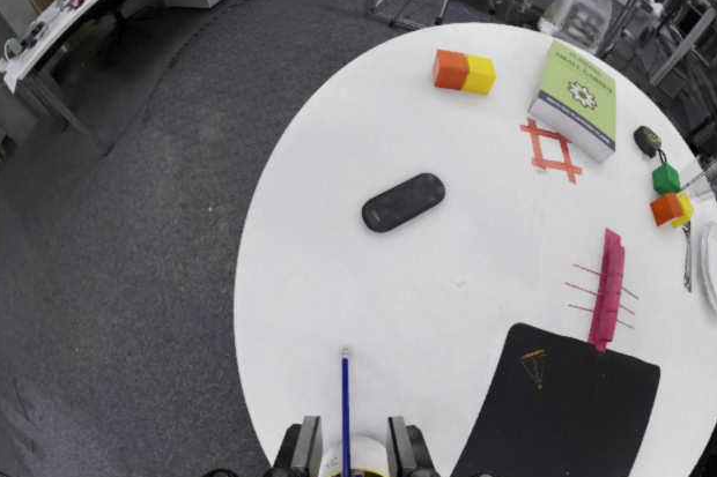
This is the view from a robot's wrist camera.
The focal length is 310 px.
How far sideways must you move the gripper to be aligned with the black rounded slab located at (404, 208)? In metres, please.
0.062 metres right
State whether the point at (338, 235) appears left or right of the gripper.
left
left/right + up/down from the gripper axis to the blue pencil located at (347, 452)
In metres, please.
0.007 metres left, then 0.109 metres down
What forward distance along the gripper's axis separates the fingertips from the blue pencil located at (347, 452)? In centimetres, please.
about 11.1 centimetres
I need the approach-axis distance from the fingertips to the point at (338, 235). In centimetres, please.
about 27.3 centimetres
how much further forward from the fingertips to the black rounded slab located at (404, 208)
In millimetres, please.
about 276 millimetres
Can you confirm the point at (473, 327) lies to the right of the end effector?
yes
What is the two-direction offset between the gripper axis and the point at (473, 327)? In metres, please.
0.147 metres right, then 0.030 metres down
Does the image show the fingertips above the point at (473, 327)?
no
